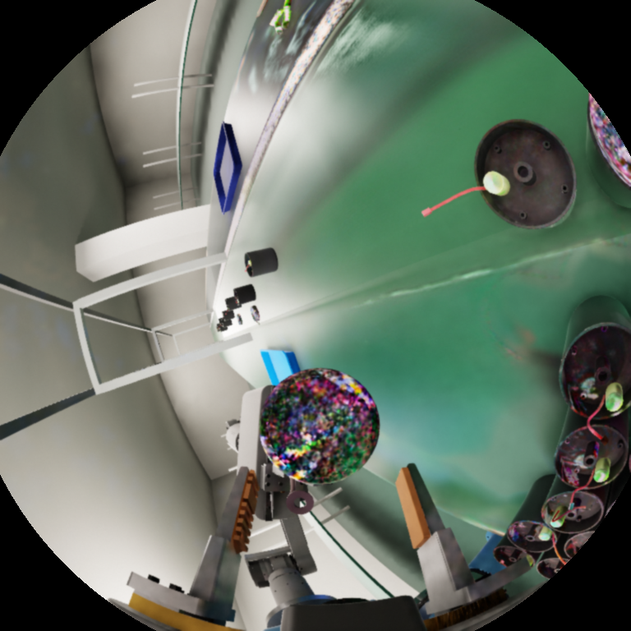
Of the black case at (591, 317) and the conveyor side rail at (307, 59), the one farther from the camera is the conveyor side rail.
Along the camera's viewing axis, the speckled round disc at (301, 436) is 0.132 m out.
The surface at (493, 244) is at a depth of 0.197 m.
The camera sees the surface at (410, 467) at a depth of 0.091 m.
